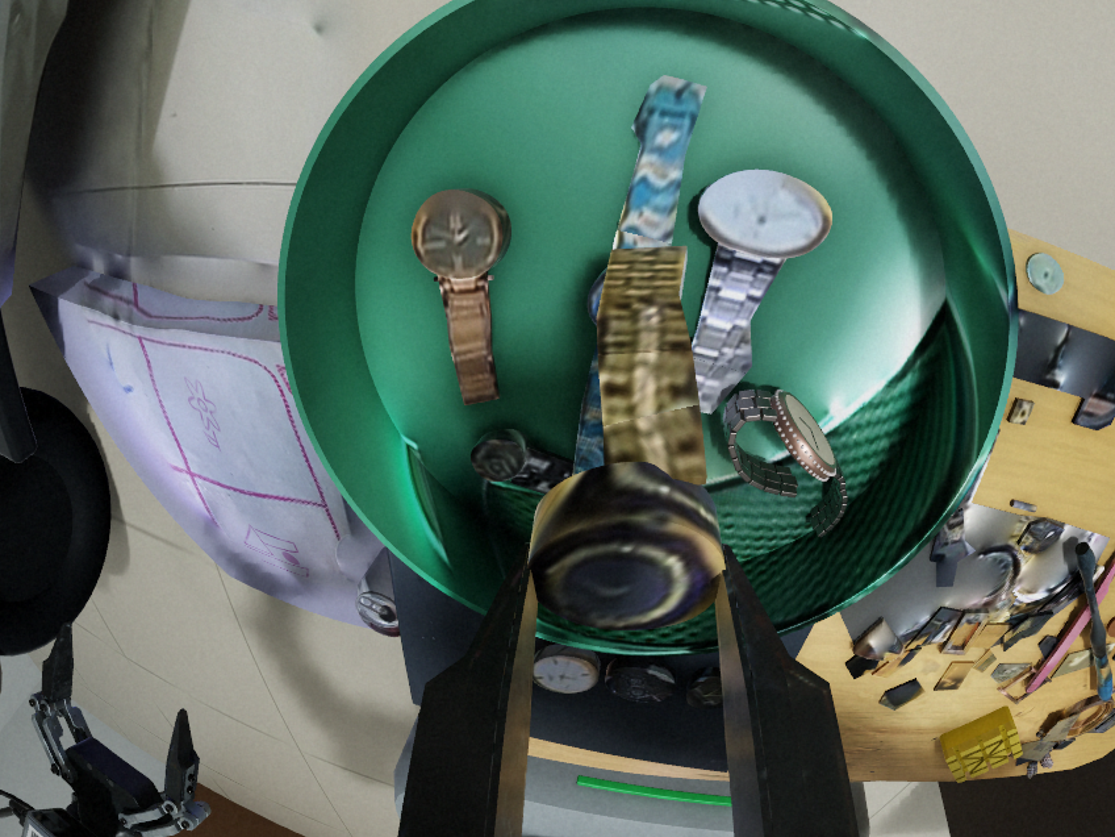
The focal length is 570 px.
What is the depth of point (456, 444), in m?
0.253
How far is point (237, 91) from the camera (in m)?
0.403
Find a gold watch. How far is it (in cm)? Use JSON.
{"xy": [602, 528], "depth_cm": 8.8}
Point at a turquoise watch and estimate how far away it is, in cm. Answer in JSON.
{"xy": [664, 116], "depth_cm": 17.6}
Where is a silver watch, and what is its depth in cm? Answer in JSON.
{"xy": [735, 211], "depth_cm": 17.7}
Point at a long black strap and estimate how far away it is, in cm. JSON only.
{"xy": [1106, 382], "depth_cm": 19.9}
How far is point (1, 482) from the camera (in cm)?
45.8
